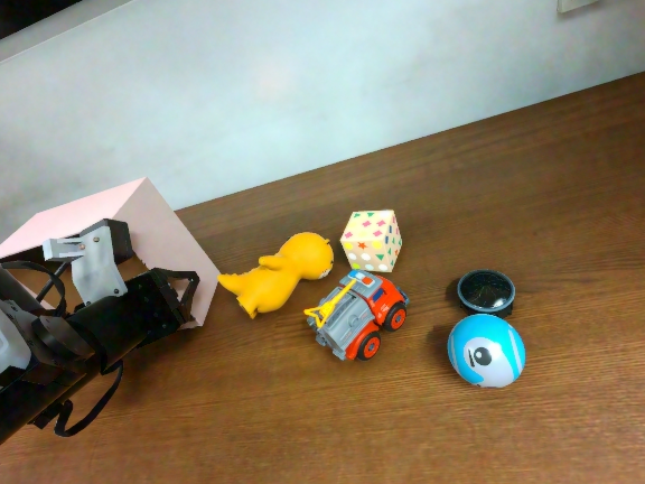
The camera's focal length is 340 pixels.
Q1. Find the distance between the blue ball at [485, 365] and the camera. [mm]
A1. It's about 261 mm away.

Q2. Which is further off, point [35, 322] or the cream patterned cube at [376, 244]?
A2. The cream patterned cube at [376, 244] is deeper.

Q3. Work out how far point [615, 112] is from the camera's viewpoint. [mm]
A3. 519 mm or so.

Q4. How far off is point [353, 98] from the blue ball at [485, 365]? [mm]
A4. About 524 mm apart.

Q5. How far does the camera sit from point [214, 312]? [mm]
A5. Point [214, 312] sits about 497 mm away.

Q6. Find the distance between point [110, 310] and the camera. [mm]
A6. I'd estimate 323 mm.

